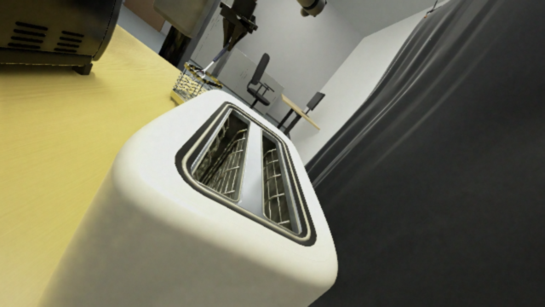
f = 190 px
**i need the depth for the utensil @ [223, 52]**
Depth: 56.0 centimetres.

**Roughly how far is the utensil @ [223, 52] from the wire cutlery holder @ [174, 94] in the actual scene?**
19.2 centimetres or so.

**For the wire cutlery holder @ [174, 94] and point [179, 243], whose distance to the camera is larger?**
It would be the wire cutlery holder @ [174, 94].

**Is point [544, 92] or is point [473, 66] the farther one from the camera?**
Point [473, 66] is more distant.

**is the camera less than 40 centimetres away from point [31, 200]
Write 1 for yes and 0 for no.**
1

